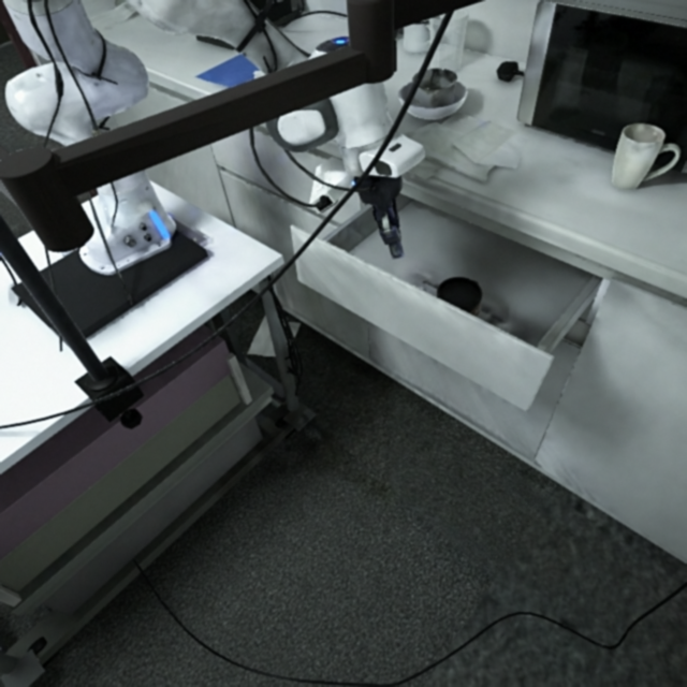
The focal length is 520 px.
Query: Is the point at column 205, row 24 farther from the camera than the tall white mug seen at column 640, row 136, or is it the other way around?
Result: The tall white mug seen at column 640, row 136.
Query: Compute the depth of the paper towel seen at column 491, row 150 in camera coordinates.
Result: 1118 mm.
Query: Straight-line distance, the paper towel seen at column 491, row 150 to the tall white mug seen at column 640, row 136?
Result: 279 mm.
